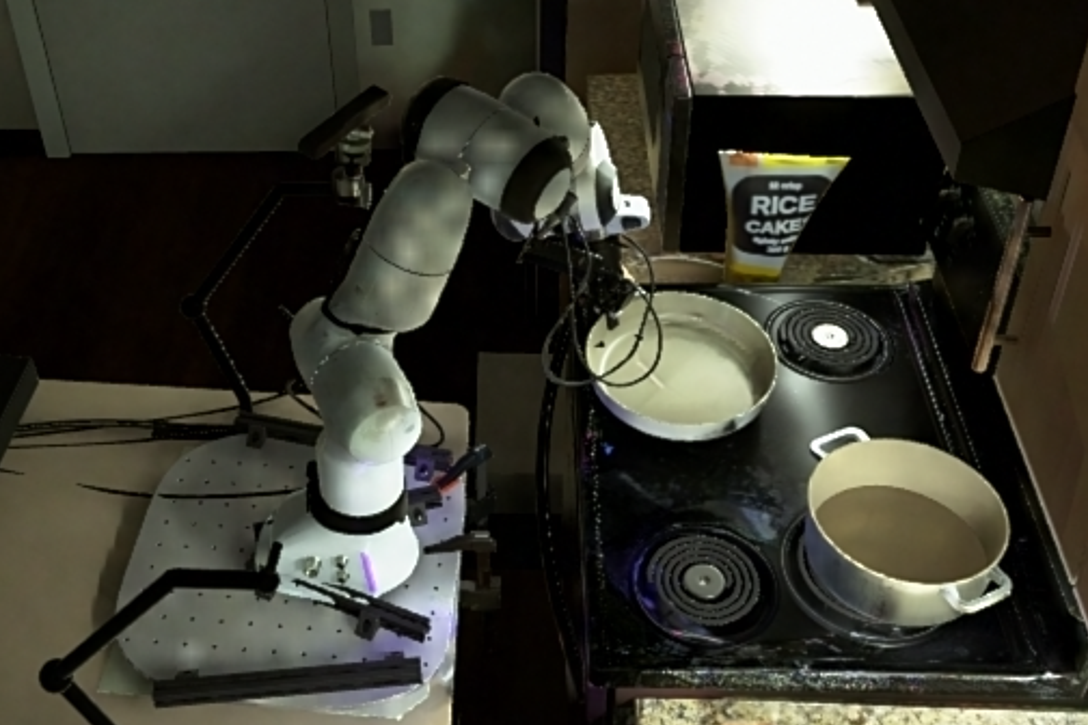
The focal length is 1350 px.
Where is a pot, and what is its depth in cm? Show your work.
Pixel: (946, 534)
Edges: (805, 527), (1009, 527)
Size in pixels = 1009 - 805 = 204 px
Real size ~ 25.5 cm
Depth = focal length * real size / size in pixels = 1350 * 25.5 / 204 = 168.8 cm
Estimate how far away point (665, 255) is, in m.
2.443
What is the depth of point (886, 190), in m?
2.304
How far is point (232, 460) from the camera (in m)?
2.038
